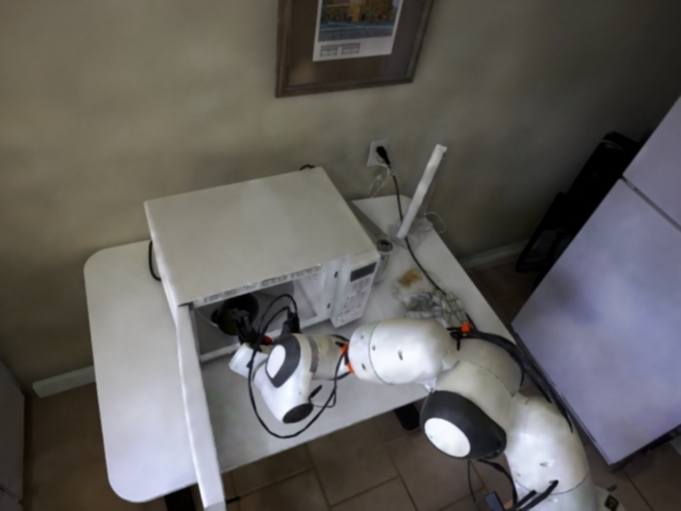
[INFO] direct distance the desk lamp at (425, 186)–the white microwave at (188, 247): 0.76 metres
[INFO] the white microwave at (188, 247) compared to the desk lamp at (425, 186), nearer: the white microwave
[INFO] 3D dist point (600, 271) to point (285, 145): 1.31 metres
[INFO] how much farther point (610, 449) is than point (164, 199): 0.73 metres
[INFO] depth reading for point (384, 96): 1.55 metres
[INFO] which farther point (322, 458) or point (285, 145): point (322, 458)
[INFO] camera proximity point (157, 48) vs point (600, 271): point (157, 48)
